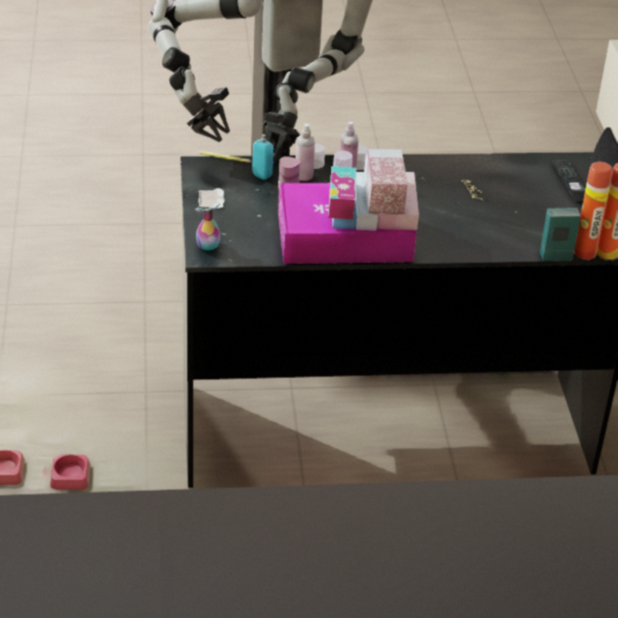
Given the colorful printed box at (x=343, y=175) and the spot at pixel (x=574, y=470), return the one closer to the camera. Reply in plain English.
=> The colorful printed box at (x=343, y=175), by the look of it.
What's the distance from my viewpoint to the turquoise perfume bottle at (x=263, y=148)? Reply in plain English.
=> The camera is 13.8 feet from the turquoise perfume bottle at (x=263, y=148).
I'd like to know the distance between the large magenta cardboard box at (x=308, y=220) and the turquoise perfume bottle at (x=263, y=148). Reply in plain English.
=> Somewhere around 1.2 feet.
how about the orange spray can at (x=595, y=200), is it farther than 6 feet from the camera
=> yes
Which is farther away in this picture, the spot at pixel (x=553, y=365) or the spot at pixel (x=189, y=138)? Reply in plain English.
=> That would be the spot at pixel (x=189, y=138).
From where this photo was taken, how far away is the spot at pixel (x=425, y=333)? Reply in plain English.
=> That's 13.7 feet.
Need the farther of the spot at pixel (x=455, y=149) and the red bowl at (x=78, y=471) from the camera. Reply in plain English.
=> I think the spot at pixel (x=455, y=149).
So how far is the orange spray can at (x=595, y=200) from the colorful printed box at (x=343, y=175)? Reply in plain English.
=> I'd say 2.2 feet.
